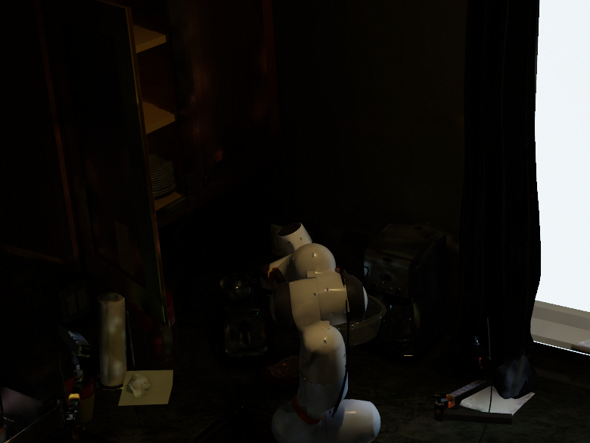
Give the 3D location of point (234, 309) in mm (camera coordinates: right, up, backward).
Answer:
(-184, -269, -3215)

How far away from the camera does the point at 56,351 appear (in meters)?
3.298

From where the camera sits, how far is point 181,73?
2962 millimetres

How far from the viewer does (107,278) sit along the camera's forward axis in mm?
2691

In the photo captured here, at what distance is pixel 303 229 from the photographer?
278.3cm

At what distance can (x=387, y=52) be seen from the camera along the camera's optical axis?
123.84 inches

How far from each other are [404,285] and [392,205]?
1.037 feet

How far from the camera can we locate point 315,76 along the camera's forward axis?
332.2 centimetres

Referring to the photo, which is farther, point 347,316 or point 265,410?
point 265,410

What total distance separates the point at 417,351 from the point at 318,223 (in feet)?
1.911

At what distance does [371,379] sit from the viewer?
10.370 ft

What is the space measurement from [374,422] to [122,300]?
0.982 metres

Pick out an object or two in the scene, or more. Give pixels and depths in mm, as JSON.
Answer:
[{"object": "coffee maker", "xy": [395, 251], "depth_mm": 3152}, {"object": "cabinet door", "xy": [100, 200], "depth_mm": 2587}, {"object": "paper towel roll", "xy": [113, 313], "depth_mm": 3098}]

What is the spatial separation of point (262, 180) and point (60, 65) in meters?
1.165

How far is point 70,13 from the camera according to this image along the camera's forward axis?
2408 millimetres

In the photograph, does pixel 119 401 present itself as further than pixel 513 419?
Yes

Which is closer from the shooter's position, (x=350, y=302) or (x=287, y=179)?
(x=350, y=302)

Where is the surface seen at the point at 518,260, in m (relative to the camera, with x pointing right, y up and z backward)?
(0.645, -0.112, -3.053)
